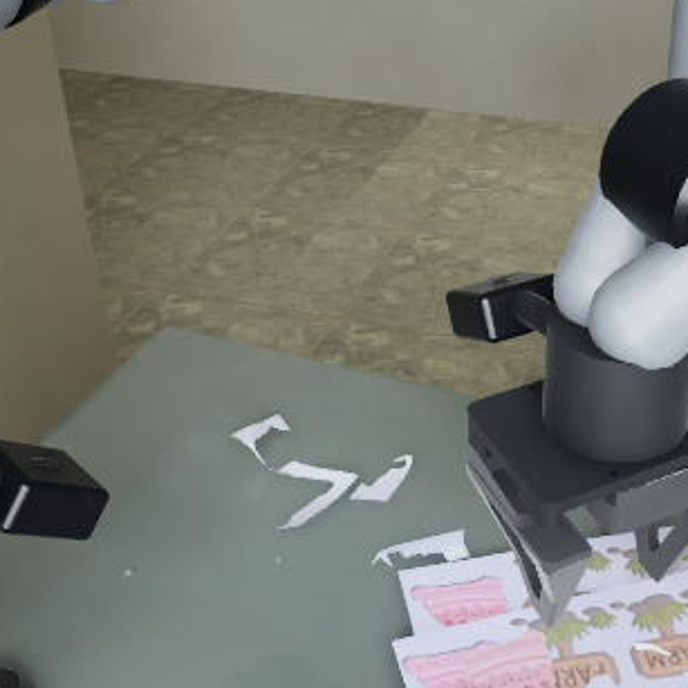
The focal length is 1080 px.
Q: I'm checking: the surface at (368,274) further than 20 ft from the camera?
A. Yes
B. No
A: B
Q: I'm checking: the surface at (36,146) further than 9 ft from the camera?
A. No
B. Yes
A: A
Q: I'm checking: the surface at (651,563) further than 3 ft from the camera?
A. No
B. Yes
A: A
